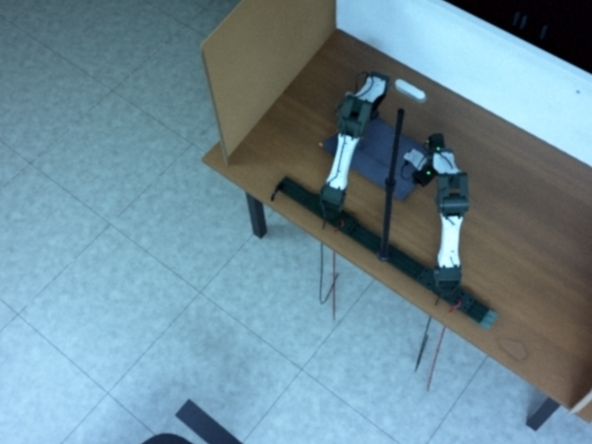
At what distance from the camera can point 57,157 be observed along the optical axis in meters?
3.87

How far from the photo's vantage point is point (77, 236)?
363.1cm

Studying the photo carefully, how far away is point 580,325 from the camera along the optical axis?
2.54 meters

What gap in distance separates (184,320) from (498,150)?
1.56m

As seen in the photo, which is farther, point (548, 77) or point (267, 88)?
point (267, 88)

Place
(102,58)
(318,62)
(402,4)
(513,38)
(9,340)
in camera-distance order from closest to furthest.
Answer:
(513,38)
(402,4)
(318,62)
(9,340)
(102,58)

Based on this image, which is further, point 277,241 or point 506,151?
point 277,241

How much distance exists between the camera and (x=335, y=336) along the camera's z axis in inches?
130.94

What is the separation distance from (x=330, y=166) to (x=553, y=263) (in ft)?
2.92

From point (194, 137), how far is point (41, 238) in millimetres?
920

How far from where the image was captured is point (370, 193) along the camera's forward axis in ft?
9.26

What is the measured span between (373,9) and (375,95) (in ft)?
1.87

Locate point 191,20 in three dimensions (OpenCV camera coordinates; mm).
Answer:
(-609, -1171, 4302)

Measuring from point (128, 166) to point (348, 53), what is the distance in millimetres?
1341

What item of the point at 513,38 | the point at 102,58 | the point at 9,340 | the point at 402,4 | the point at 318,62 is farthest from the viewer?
the point at 102,58

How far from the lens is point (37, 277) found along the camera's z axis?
353.1cm

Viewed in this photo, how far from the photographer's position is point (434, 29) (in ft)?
9.35

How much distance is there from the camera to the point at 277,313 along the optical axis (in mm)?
3392

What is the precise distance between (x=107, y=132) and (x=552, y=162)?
7.438ft

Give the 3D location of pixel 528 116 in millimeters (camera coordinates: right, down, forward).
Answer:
(894, -407, 2867)

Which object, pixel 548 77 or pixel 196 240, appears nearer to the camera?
pixel 548 77

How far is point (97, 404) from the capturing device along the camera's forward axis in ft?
10.56

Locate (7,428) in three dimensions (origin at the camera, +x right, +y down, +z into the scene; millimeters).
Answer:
(-1232, 883, 3183)
